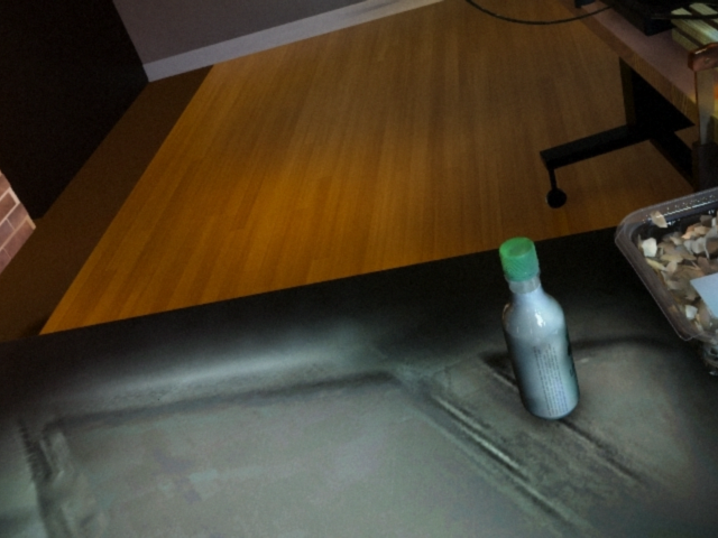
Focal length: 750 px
Tell me how far it is between the spot at (221, 380) and the green capped bottle at (541, 396). (in centimeters) Roughly is fine. Tell me briefly.
Answer: roughly 34 cm
Find the distance between the green capped bottle at (541, 396) and the camera. (in centimeters) Roughly is fine. Tell me briefly.
Answer: About 60 cm.
Depth check: which is nearer the camera, the spot at (539, 464) or the spot at (376, 359)? Tell me briefly.
Answer: Looks like the spot at (539, 464).
What is the distance between the camera and the spot at (471, 389)? (in centimeters) Roughly is fine. Tell me briefly.
Answer: Approximately 68 cm.
